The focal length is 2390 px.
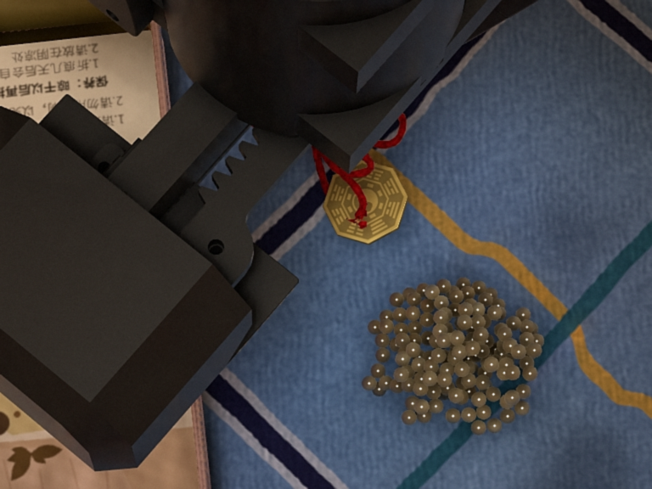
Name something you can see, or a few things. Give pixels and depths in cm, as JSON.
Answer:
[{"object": "bead chain", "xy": [438, 338], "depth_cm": 67.5}, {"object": "red cord coin pendant", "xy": [365, 216], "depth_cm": 70.4}]

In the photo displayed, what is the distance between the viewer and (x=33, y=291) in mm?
427

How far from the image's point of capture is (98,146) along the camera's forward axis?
0.47 m

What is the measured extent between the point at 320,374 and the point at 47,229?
0.27m

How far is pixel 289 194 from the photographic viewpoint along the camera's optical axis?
0.71 m

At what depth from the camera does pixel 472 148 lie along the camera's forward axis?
0.71m

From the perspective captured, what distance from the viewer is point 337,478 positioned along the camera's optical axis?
2.237 ft

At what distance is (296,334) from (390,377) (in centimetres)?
3.2

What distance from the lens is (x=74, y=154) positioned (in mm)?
434

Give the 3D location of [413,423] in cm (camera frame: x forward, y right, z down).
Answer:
(67.6, 2.5, 5.0)

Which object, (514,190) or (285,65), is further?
(514,190)

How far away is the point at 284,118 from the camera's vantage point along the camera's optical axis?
437 mm

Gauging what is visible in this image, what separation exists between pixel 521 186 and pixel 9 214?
0.972ft

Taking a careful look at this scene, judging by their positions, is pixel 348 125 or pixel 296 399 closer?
pixel 348 125

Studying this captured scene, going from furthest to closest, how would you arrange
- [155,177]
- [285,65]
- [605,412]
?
[605,412], [155,177], [285,65]

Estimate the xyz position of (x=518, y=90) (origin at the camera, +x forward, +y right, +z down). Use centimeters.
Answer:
(71.2, 5.7, -4.6)

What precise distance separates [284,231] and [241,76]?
11.13 inches

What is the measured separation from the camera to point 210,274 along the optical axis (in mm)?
429
